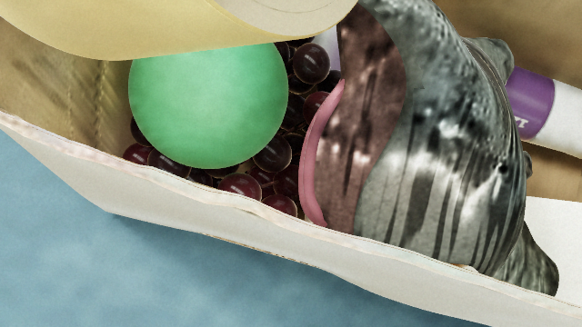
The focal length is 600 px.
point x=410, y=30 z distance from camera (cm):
19.6
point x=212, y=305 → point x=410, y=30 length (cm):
16.4
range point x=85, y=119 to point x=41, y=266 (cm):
10.3
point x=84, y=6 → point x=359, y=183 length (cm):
12.5
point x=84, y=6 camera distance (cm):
10.5
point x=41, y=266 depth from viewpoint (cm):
28.6
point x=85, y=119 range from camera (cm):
21.9
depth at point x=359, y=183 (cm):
20.9
